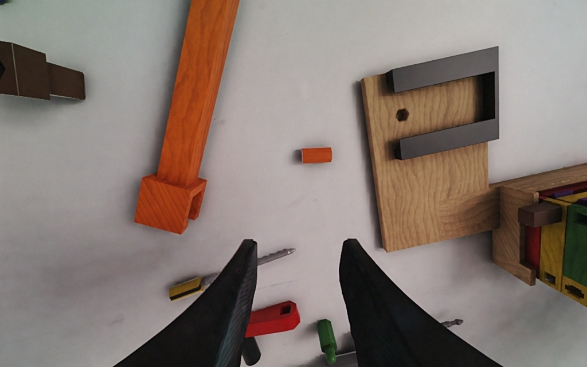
Between the dark brown block at (31, 79) and the yellow block at (556, 238), the one more in the foreground is the dark brown block.
The crank at (262, 317) is at a depth of 203 mm.
In this image, the depth of the orange faceted peg at (309, 153) is roughly 174 mm.
The spot at (166, 23) lies at roughly 161 mm from the camera.
